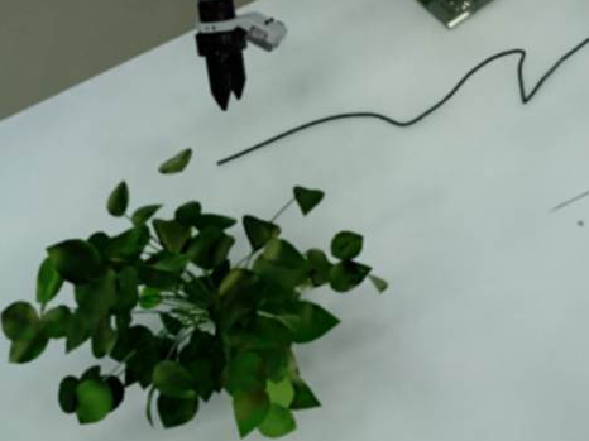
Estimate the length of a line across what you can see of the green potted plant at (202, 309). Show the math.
True size ~ 36.4 cm
Edge pixels: (11, 303), (333, 314)
Size in the image = sqrt((333 - 11)**2 + (314 - 303)**2) = 322 px
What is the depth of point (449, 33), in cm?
114.2
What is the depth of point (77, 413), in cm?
69.4
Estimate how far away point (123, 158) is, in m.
1.146
